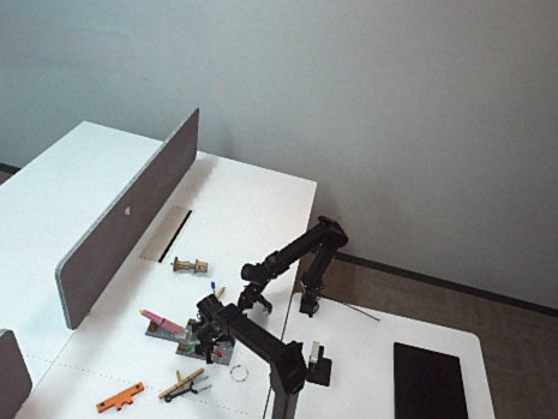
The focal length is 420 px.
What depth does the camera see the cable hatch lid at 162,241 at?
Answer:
Close to 1.90 meters.
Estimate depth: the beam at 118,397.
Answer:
1.33 meters, roughly.
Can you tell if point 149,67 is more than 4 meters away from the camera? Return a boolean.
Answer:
False
